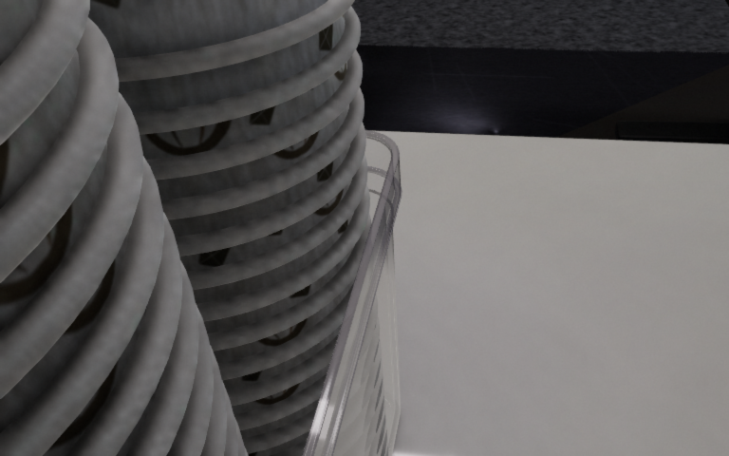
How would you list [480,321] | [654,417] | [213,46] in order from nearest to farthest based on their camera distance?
1. [213,46]
2. [654,417]
3. [480,321]

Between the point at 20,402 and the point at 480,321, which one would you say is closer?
the point at 20,402

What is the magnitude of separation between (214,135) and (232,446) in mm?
62

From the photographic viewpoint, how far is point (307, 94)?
16.1cm

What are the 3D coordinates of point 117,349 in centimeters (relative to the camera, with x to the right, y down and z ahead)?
(-2.5, 1.2, 7.8)

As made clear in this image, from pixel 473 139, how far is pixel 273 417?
0.289 meters

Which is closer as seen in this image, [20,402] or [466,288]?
[20,402]

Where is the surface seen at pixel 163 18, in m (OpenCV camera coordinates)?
(-0.036, -0.037, 0.136)

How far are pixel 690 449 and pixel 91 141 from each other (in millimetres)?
266

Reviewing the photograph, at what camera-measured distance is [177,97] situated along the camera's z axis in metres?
0.144

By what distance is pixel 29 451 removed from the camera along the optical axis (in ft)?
0.227

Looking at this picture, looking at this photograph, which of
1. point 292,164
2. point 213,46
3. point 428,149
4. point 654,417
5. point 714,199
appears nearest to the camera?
point 213,46

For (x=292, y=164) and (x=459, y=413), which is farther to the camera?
(x=459, y=413)

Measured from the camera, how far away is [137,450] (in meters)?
0.088

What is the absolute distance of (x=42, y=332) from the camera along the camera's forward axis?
6.7 cm

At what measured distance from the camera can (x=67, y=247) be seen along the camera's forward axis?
7.4 cm

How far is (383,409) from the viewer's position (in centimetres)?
24.4

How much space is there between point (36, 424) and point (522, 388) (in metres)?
0.256

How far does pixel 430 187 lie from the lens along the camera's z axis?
41.5cm

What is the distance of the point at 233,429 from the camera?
0.406 ft

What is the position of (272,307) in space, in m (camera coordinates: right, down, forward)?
(-0.022, 0.019, 0.181)

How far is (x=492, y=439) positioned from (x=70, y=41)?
9.84 inches

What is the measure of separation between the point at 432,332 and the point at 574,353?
6.0 centimetres
